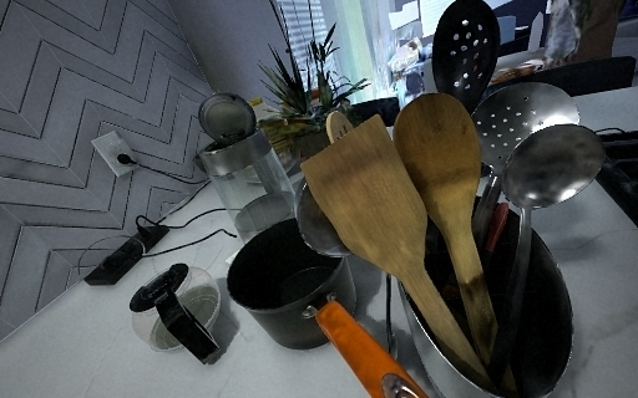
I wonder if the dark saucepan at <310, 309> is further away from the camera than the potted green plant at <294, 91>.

No

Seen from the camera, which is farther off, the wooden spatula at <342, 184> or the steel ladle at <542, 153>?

The steel ladle

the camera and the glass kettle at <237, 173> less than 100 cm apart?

Yes

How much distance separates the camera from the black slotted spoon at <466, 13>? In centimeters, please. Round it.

Around 26 cm

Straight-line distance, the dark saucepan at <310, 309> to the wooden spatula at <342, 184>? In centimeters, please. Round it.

Around 19 cm

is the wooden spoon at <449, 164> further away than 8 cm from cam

Yes

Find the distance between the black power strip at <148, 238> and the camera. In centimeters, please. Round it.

Around 72 cm

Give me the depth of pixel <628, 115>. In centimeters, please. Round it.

Around 57 cm

